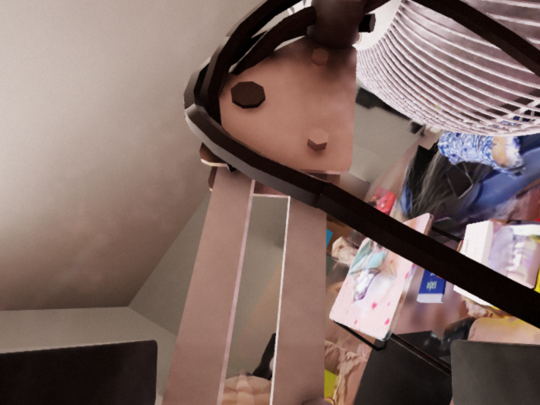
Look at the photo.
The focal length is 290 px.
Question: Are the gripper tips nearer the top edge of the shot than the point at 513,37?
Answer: No.

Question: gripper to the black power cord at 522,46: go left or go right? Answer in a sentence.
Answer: The black power cord at 522,46 is positioned to the gripper's right.

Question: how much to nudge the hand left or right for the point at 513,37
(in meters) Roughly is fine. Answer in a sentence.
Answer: Laterally, the point at 513,37 lies away from the gripper tips by 0.06 m to the right.

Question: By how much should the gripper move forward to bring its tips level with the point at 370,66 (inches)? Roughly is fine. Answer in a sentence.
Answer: The axial distance from the jaws to the point at 370,66 is 3 in.

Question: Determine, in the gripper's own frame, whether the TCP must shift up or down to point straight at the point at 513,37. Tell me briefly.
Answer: It's up.

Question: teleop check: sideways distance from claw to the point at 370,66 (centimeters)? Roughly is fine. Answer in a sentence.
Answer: To be in line with the point at 370,66, the fingertips should slide 4 cm to the right.

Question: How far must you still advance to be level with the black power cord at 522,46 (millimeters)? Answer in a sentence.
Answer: Moving straight along its axis, the tool tip reaches the level of the black power cord at 522,46 after 14 mm.

